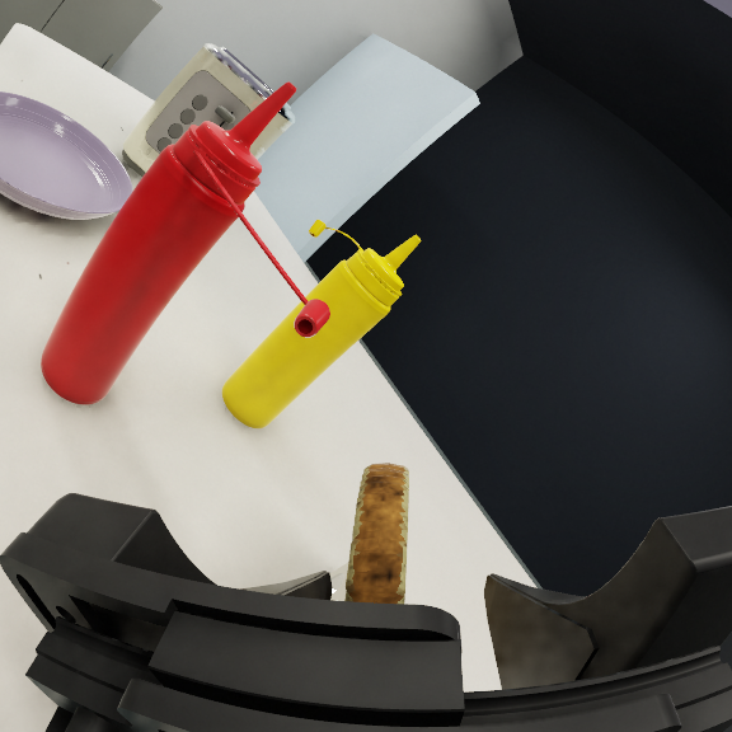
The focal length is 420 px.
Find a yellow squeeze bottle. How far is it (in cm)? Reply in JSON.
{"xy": [266, 394], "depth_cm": 28.3}
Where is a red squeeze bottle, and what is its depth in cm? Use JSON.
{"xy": [189, 221], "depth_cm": 14.7}
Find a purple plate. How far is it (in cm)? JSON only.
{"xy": [37, 135], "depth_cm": 26.1}
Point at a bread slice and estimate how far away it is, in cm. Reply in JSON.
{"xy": [388, 526], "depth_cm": 14.6}
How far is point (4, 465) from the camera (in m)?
0.123
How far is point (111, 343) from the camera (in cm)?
16.6
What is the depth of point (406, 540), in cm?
14.3
